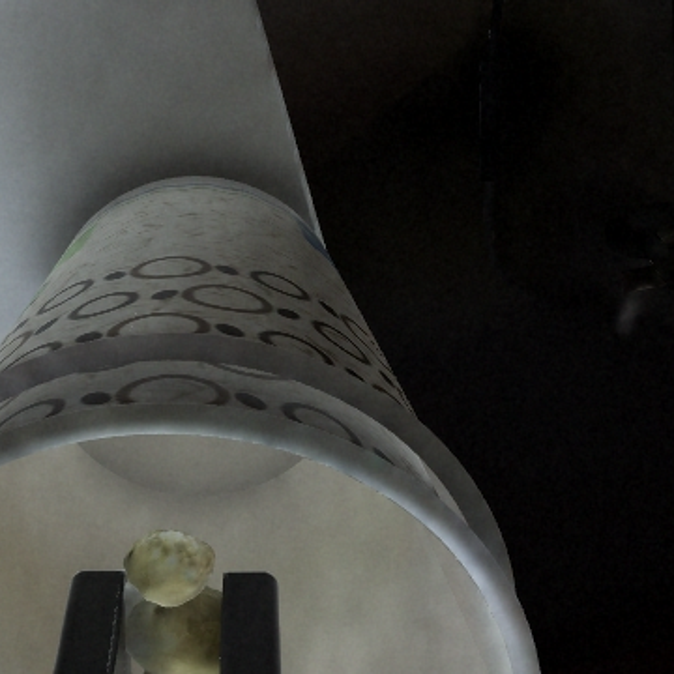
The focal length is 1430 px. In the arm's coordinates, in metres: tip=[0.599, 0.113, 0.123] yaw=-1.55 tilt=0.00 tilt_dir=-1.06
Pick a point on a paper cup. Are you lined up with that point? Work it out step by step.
Paper cup: at (238, 270)
Spot straight below the gripper: (193, 342)
Error right in the picture ≈ 0.009 m
Error up in the picture ≈ 0.032 m
Picture right, in the arm's axes = (cos(yaw), sin(yaw)) = (cos(-1.55), sin(-1.55)) = (0.021, -1.000)
Picture up, in the arm's axes = (-sin(yaw), cos(yaw)) = (1.000, 0.021)
Move = error right × picture right + error up × picture up = 0.009 × (0.021, -1.000) + 0.032 × (1.000, 0.021) = (0.032, -0.008) m
New position = tip + move = (0.599, 0.113) + (0.032, -0.008) = (0.631, 0.105) m
Length of the move = √(0.032² + (-0.008)²) = 0.033 m
Lined up (within 0.02 m)? 0.033 ≥ 0.02, so no
